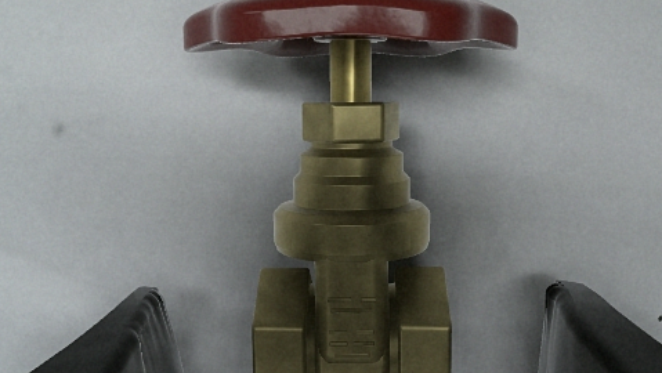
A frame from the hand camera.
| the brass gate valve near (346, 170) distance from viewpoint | 12 centimeters |
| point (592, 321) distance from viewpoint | 11 centimeters |
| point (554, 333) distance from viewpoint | 12 centimeters |
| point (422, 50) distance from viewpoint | 14 centimeters |
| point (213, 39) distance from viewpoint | 11 centimeters |
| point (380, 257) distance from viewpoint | 11 centimeters |
